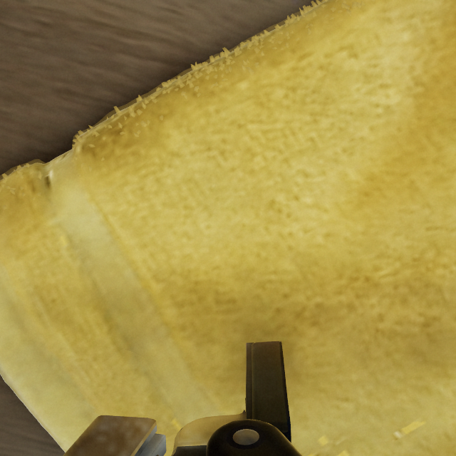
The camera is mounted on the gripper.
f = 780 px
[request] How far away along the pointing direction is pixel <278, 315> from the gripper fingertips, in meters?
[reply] approximately 0.031 m
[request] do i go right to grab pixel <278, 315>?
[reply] no
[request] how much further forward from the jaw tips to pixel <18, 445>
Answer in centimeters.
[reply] approximately 5.2 cm
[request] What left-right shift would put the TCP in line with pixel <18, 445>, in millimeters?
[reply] left by 100 mm
